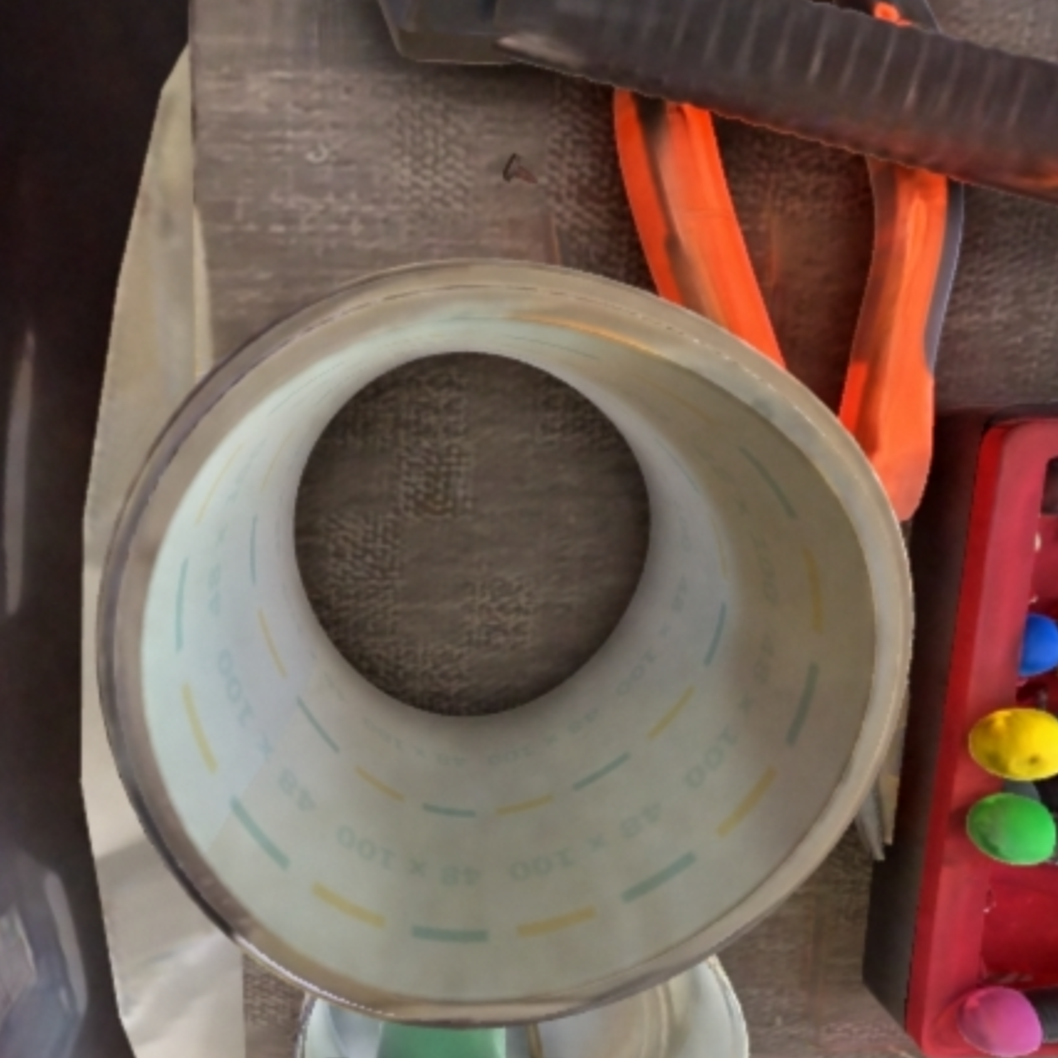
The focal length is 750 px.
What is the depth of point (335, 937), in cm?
8.8
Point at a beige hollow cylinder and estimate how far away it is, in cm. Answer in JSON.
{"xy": [699, 774], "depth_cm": 10.7}
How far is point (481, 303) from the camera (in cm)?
7.1
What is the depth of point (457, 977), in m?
0.090
